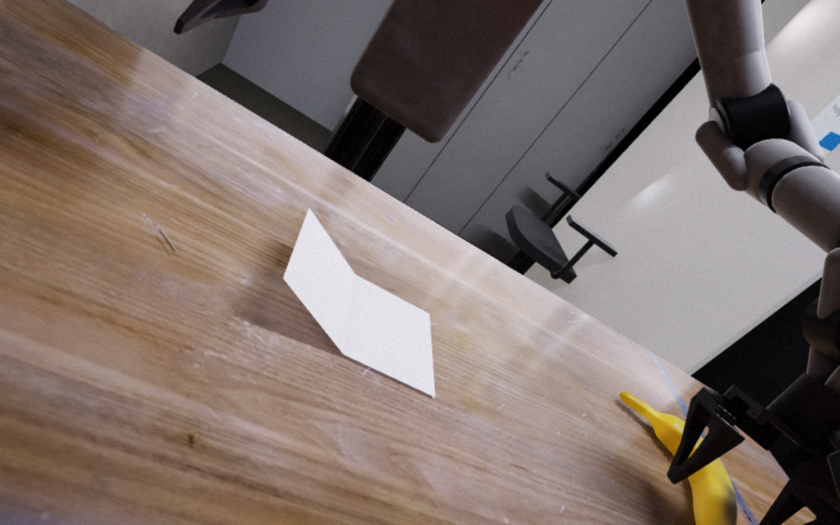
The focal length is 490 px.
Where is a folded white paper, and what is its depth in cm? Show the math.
Position in the image: (331, 301)
Edge pixels: (292, 251), (433, 376)
Size in pixels = √((433 - 292)² + (376 - 251)²) = 188 px
Real size ≈ 14.8 cm
Depth = focal length · real size / size in pixels = 490 · 14.8 / 188 = 38.6 cm
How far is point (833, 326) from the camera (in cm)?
39.4
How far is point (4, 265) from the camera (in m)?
0.25
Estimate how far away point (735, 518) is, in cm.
44.9
